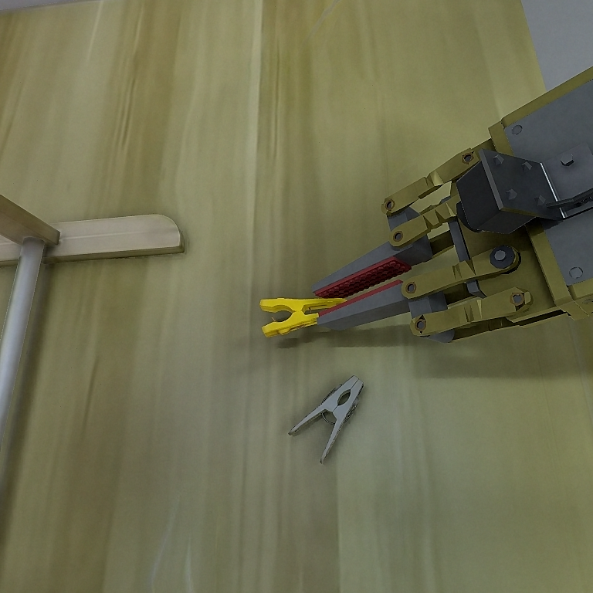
The distance between the camera and the spot at pixel x=273, y=341 comes out to 302 millimetres.
Of the pair the wooden drying rack seen at x=161, y=238 and the grey clip seen at x=347, y=387, the one farther out is the wooden drying rack.
The scene depth at the yellow clothes clip seen at x=290, y=306 is 273 millimetres.
In this image, the depth of the spot at pixel x=45, y=257 is roughly 336 millimetres.
Depth comparison of the spot at pixel x=1, y=263 and the spot at pixel x=135, y=472: the farther is the spot at pixel x=1, y=263.
The distance between the lens and the spot at pixel x=255, y=266 is 325 millimetres.
In this image, the depth of the spot at pixel x=115, y=306 is roughly 327 millimetres.
The estimated distance from the grey clip seen at x=347, y=387 to the wooden drying rack seen at x=161, y=238 is 176 millimetres.
